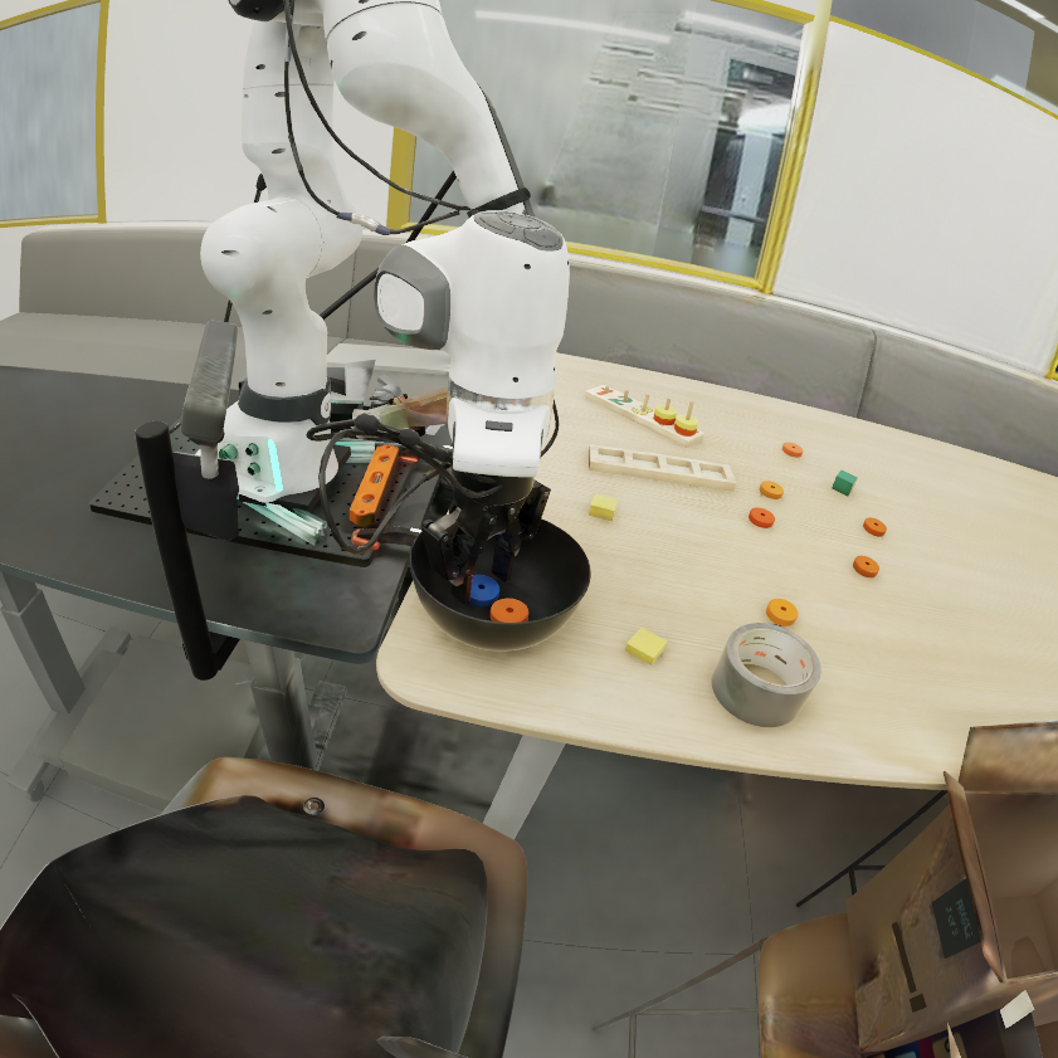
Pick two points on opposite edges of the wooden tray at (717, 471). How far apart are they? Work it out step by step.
Actual span: about 21.7 cm
Edges: (588, 456), (734, 478)
Span in the image = sqrt((734 - 588)^2 + (478 - 456)^2) = 148 px
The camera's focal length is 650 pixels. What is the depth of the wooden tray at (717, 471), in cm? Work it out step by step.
Depth = focal length * actual span / span in the image = 650 * 21.7 / 148 = 95.3 cm
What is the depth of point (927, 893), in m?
0.472
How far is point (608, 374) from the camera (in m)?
1.228
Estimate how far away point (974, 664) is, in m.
0.630
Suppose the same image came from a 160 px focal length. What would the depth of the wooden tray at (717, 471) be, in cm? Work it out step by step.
Depth = focal length * actual span / span in the image = 160 * 21.7 / 148 = 23.5 cm
